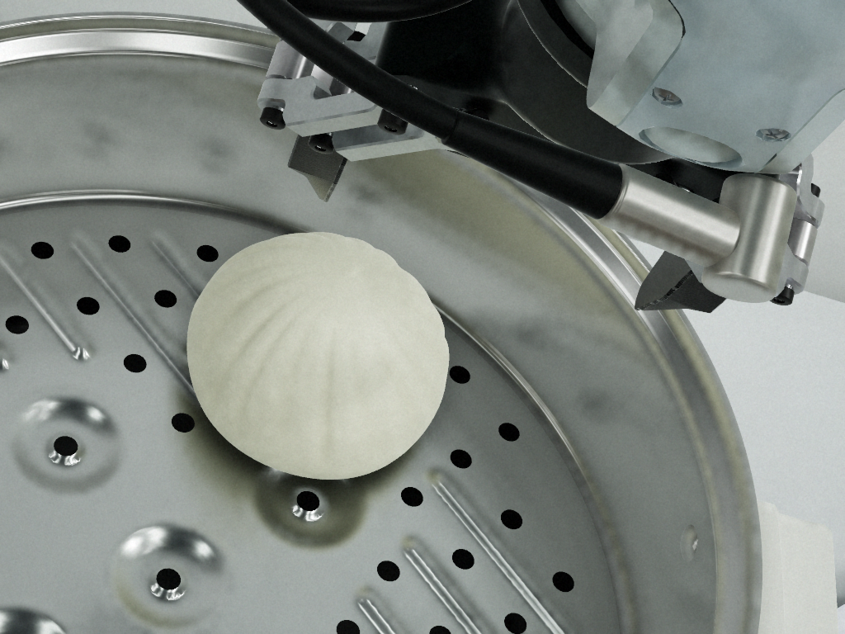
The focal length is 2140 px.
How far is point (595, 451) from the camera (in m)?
0.658
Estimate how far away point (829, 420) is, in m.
0.894
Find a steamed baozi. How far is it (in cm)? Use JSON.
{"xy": [345, 333], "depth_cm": 60.6}
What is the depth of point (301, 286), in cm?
61.0
